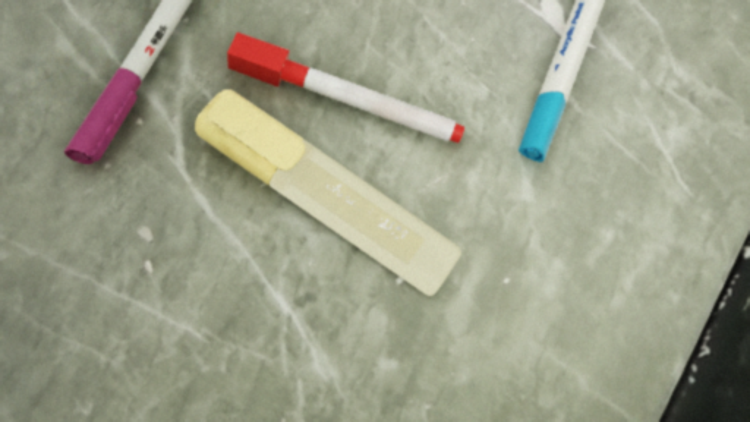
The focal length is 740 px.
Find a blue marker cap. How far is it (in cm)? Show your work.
Position in the image: (542, 123)
Edges: (529, 158), (555, 91)
Size in the image = sqrt((555 - 529)^2 + (158 - 91)^2) = 72 px
Actual size ≈ 3.2 cm
Depth = focal length * actual size / size in the image = 740 * 3.2 / 72 = 32.9 cm
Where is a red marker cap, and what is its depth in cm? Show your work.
Position in the image: (255, 54)
Edges: (228, 49), (305, 76)
Size in the image = sqrt((305 - 228)^2 + (76 - 49)^2) = 82 px
Actual size ≈ 3.4 cm
Depth = focal length * actual size / size in the image = 740 * 3.4 / 82 = 30.7 cm
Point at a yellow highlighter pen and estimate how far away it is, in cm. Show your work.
Position in the image: (390, 246)
Edges: (293, 167), (448, 274)
Size in the image = sqrt((448 - 293)^2 + (274 - 167)^2) = 188 px
Actual size ≈ 7.4 cm
Depth = focal length * actual size / size in the image = 740 * 7.4 / 188 = 29.1 cm
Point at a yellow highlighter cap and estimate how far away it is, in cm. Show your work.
Position in the image: (254, 128)
Edges: (206, 107), (293, 166)
Size in the image = sqrt((293 - 206)^2 + (166 - 107)^2) = 105 px
Actual size ≈ 4.4 cm
Depth = focal length * actual size / size in the image = 740 * 4.4 / 105 = 31.0 cm
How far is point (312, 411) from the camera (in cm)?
28.0
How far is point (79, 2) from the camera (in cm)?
32.2
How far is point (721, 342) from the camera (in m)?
0.31
